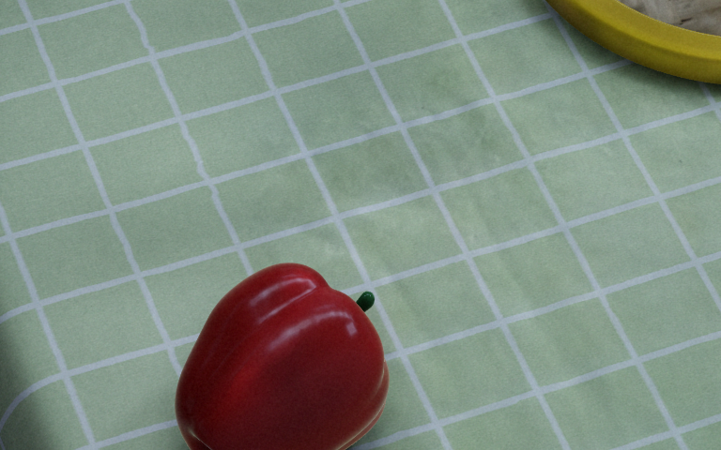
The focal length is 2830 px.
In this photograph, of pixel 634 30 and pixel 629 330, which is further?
pixel 634 30

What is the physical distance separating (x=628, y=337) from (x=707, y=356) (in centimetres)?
3.5

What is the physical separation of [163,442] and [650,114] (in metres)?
0.287

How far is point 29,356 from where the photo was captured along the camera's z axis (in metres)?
1.230

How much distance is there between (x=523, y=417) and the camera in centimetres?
121.7

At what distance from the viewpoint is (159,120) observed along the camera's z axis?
131.1cm

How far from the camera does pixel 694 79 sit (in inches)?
52.50

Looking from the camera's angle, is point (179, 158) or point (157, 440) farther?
point (179, 158)

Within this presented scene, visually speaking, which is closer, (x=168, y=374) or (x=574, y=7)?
(x=168, y=374)

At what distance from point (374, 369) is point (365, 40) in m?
0.232

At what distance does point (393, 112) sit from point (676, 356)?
0.599 ft

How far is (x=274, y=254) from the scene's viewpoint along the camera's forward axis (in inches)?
49.86

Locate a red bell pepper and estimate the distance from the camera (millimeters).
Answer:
(275,367), 1155 millimeters

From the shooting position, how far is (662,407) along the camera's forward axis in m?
1.223

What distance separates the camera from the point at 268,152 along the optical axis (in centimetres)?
130.1

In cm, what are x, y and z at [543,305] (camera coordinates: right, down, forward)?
(8.1, 3.6, 125.4)

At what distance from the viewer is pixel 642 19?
1334 millimetres

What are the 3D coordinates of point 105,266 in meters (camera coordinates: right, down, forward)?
(-0.113, 0.019, 1.259)
